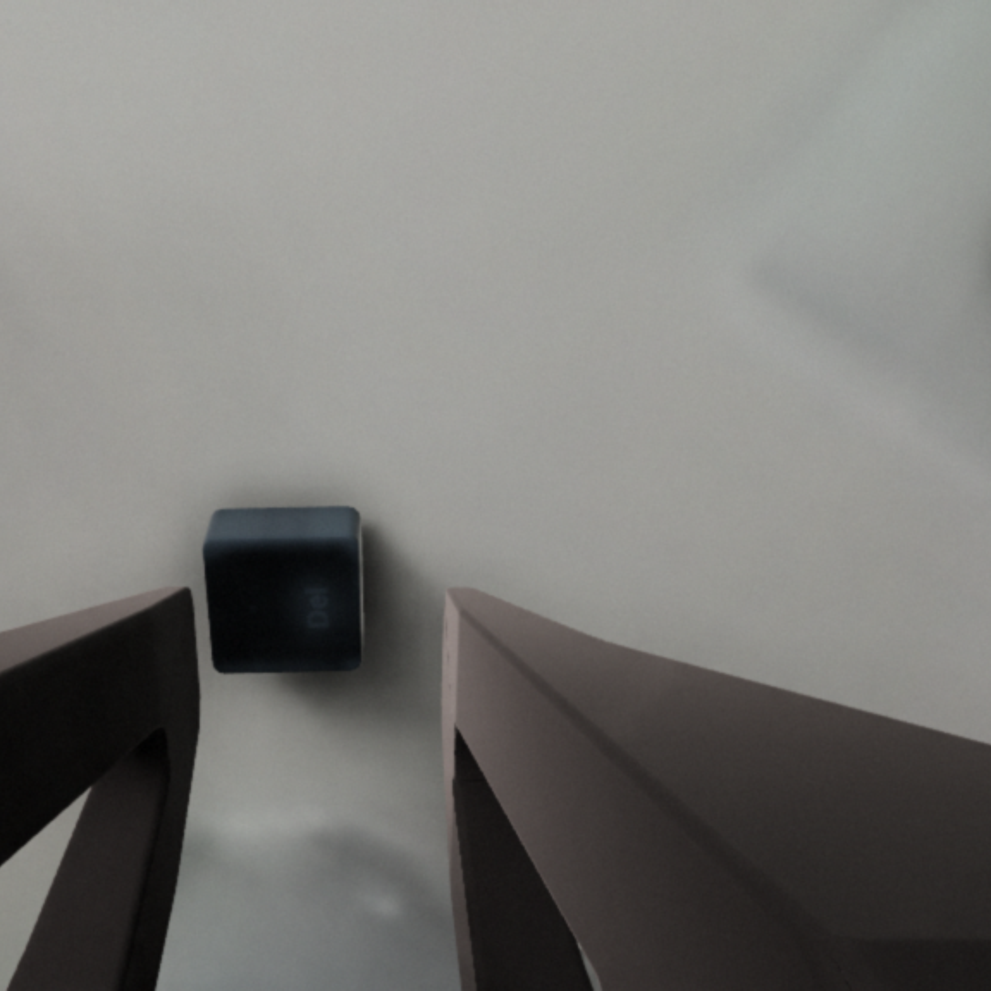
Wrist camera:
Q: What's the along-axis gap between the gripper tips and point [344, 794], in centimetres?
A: Point [344, 794] is 1.8 cm ahead.
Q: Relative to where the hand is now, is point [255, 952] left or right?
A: Left, I think.
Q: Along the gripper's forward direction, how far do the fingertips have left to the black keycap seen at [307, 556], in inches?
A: About 0.4 in.
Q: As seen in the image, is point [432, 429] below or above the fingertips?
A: Point [432, 429] appears above the fingertips in the image.
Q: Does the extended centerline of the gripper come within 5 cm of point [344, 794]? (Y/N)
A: Y
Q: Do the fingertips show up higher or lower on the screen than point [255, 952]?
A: In the image, the fingertips appear higher than point [255, 952].
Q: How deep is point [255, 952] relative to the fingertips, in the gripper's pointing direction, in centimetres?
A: 1.8 cm from the fingertips.
